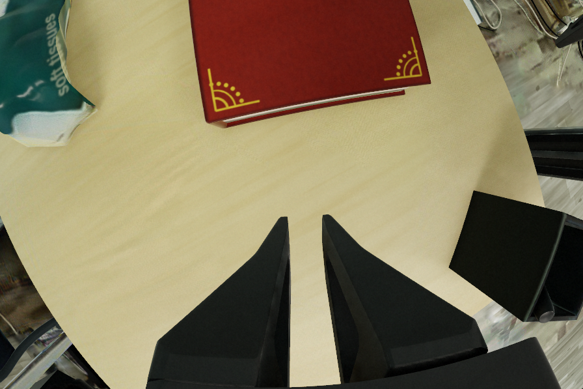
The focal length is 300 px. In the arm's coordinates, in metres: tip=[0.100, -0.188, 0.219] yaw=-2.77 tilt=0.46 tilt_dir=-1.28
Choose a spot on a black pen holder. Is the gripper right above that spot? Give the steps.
Black pen holder: at (552, 240)
Where the gripper would land: (292, 184)
Gap right in the picture ≈ 0.179 m
Gap up in the picture ≈ -0.039 m
Picture right, in the arm's axes = (cos(yaw), sin(yaw)) = (cos(-2.77), sin(-2.77)) = (-0.932, -0.363)
Picture up, in the arm's axes = (-sin(yaw), cos(yaw)) = (0.363, -0.932)
Move = gap right * picture right + gap up * picture up = 0.179 * (-0.932, -0.363) + (-0.039) * (0.363, -0.932) = (-0.181, -0.029) m
Target = tip + move = (0.100, -0.188) + (-0.181, -0.029) = (-0.081, -0.217) m
Distance to move = sqrt((-0.181)^2 + (-0.029)^2) = 0.183 m
Lined up (within 0.02 m)? 0.183 >= 0.02, so no
